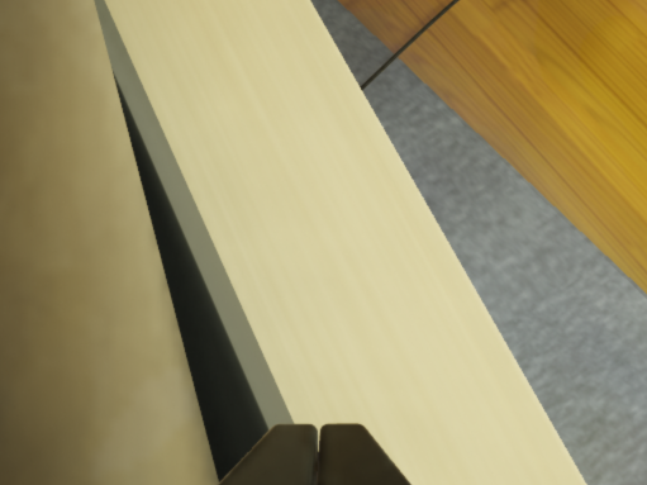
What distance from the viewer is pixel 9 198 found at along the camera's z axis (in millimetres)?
105

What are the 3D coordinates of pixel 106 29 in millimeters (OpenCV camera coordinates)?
(-105, -103, 436)

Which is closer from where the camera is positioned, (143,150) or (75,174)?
(75,174)

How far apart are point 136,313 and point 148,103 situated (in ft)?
0.92

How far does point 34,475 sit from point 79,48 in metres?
0.18

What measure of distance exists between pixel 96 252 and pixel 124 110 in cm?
21.6

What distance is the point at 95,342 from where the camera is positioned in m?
0.13

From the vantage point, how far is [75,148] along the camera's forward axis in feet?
0.57

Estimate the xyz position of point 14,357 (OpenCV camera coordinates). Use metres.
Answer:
(-0.030, 0.011, 0.086)

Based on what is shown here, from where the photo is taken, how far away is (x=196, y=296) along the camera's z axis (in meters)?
0.33

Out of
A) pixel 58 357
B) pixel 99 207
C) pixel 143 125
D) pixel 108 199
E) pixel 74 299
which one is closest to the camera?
pixel 58 357

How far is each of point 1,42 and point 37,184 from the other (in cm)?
2.2

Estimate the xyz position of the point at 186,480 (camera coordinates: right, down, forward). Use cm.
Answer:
(-3.0, 5.3, 19.8)

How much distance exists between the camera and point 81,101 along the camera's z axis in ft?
0.69

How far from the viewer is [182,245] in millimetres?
341

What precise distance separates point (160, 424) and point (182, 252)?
163mm

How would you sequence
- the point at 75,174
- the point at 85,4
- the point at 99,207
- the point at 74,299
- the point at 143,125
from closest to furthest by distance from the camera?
1. the point at 74,299
2. the point at 75,174
3. the point at 99,207
4. the point at 85,4
5. the point at 143,125

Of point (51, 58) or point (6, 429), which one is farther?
point (51, 58)

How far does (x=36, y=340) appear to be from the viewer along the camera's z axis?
0.10 m

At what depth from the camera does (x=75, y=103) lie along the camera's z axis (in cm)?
19.7

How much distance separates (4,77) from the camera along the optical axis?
0.12 m

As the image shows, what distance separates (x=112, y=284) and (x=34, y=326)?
0.238 ft

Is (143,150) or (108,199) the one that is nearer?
(108,199)
